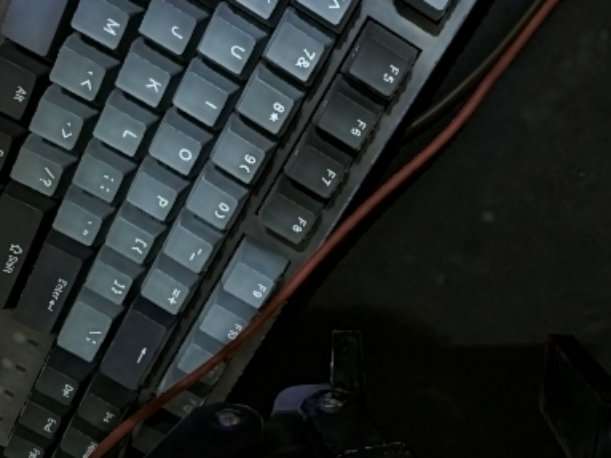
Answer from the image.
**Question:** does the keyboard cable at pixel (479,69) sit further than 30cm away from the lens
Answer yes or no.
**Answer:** No

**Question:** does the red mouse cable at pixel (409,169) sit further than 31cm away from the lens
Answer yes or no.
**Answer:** No

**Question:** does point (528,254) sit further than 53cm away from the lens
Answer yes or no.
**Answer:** No

